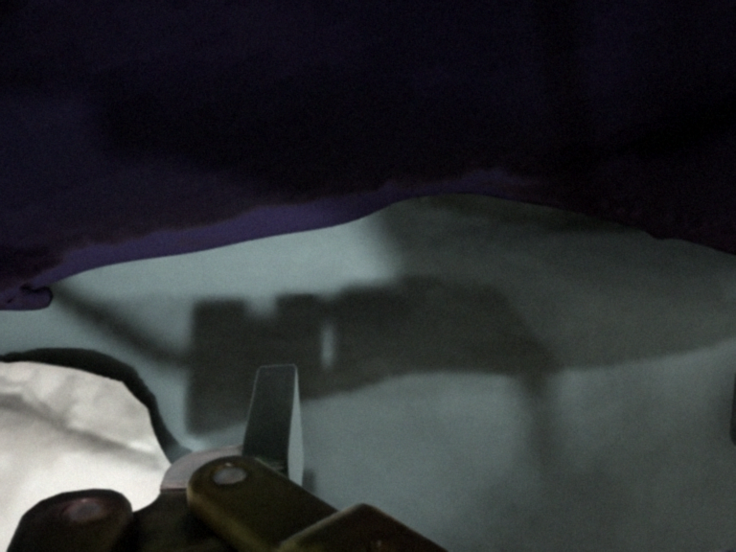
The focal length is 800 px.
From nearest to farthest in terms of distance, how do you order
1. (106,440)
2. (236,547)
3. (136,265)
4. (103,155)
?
(236,547)
(103,155)
(106,440)
(136,265)

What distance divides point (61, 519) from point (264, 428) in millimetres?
35

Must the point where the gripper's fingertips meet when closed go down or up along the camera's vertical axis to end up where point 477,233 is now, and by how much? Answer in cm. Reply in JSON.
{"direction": "up", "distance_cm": 3.1}

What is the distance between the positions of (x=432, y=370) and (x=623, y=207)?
0.068m

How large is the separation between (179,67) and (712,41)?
93mm

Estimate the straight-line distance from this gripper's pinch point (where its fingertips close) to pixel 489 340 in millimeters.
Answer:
23

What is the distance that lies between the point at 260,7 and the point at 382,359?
94 millimetres

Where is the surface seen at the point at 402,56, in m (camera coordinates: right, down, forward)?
(0.006, -0.036, 0.131)

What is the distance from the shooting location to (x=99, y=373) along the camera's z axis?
0.203 m

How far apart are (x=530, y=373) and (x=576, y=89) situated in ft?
0.253

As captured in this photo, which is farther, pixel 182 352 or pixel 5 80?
pixel 182 352

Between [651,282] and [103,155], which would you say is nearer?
[103,155]

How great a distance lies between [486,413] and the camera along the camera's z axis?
190 millimetres

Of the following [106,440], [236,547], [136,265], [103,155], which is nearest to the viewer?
[236,547]

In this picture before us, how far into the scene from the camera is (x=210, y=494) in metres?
0.105

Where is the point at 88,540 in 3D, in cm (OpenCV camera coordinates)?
(-3.4, 3.2, 9.7)

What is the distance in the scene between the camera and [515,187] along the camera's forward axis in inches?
5.41

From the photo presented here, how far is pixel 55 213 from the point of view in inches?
5.06

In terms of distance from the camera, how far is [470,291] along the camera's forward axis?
197 mm

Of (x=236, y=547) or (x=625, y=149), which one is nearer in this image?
(x=236, y=547)

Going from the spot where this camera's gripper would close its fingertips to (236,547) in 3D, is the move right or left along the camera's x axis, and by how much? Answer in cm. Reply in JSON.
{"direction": "left", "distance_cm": 4.5}

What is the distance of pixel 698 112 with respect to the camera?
0.144 meters

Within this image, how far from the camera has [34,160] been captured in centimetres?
12.3

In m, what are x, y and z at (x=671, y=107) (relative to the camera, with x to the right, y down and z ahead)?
(0.054, -0.030, 0.142)

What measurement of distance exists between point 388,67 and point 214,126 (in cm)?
3.0

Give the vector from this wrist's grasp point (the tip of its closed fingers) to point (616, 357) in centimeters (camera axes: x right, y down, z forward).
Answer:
(3.0, -0.1, 1.9)

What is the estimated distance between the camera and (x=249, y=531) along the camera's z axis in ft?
0.320
